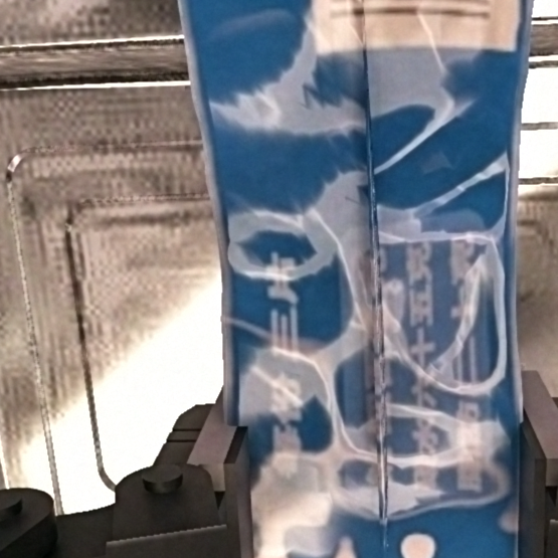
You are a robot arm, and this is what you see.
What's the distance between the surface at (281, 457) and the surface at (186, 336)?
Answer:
10.5 centimeters.
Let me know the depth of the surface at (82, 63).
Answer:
20.8 centimeters.
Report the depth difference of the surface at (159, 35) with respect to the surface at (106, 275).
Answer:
-3.5 centimeters.
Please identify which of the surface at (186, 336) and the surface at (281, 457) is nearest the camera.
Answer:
The surface at (281, 457).
